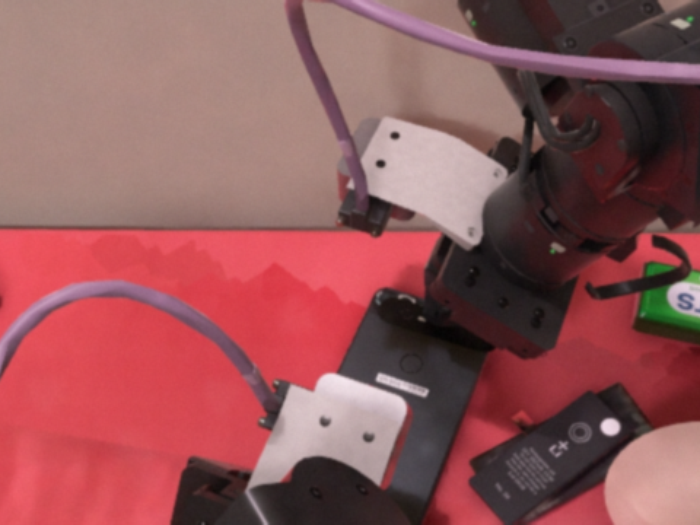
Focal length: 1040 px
is the black phone battery at pixel (503, 480) nearer to camera compared to point (40, 306)
No.

is the green mint pack at pixel (677, 311) nearer to camera compared to point (544, 10)
No.

is point (290, 43) nearer to camera compared to point (613, 70)
No.

is point (308, 177) nearer to camera compared to point (479, 212)
No.

Find the distance between point (137, 92) and the camera. Write numbers in words.
Fifty-nine centimetres.

